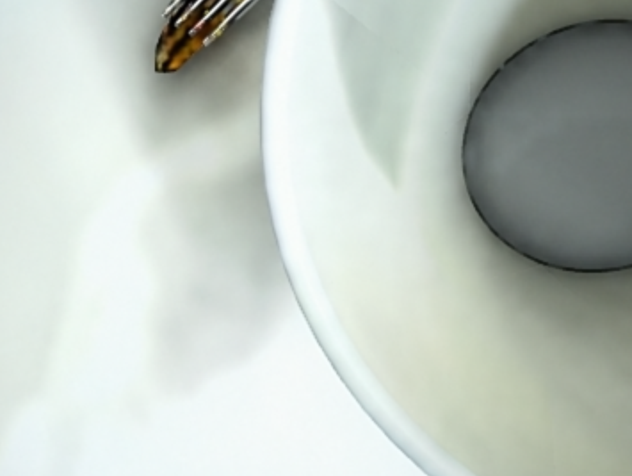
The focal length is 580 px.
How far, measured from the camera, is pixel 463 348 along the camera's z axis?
8.4 centimetres

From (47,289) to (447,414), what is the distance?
7.45 inches

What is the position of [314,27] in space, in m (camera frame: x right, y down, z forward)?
(0.000, -0.023, 0.063)

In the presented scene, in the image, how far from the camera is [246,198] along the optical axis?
18.7cm

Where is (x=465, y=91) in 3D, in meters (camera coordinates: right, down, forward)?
(0.035, -0.034, 0.141)

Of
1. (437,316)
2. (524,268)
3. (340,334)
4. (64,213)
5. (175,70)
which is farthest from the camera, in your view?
(64,213)

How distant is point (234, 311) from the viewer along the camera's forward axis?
193 millimetres

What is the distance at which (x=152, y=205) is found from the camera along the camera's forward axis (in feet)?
0.649

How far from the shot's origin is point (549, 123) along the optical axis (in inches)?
5.96

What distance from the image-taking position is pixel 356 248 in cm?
7.4

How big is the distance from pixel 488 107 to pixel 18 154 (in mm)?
166

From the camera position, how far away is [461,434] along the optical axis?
0.065 meters

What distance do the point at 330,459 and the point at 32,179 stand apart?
0.146 meters

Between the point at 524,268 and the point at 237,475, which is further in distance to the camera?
the point at 237,475

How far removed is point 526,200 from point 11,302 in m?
0.189

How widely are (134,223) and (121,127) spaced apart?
3.3 centimetres

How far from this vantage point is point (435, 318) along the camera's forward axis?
8.5 cm

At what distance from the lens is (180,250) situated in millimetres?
196

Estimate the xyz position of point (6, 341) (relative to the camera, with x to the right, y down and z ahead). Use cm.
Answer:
(-12.4, 4.1, 22.4)

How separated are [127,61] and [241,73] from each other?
0.043 m

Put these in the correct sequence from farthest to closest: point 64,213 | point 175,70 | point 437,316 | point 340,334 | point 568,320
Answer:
point 64,213, point 175,70, point 568,320, point 437,316, point 340,334

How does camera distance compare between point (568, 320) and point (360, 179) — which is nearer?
point (360, 179)

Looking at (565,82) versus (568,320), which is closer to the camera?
(568,320)
